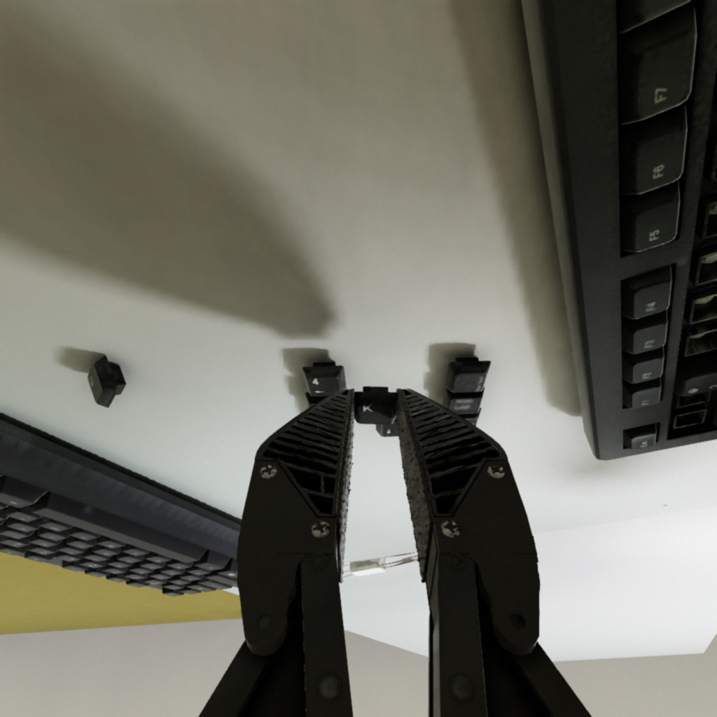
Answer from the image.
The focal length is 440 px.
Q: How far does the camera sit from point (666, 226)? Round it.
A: ~0.11 meters
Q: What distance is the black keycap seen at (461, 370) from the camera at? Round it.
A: ~0.19 meters
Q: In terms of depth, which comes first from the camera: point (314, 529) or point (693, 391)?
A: point (314, 529)
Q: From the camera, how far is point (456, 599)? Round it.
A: ~0.09 meters
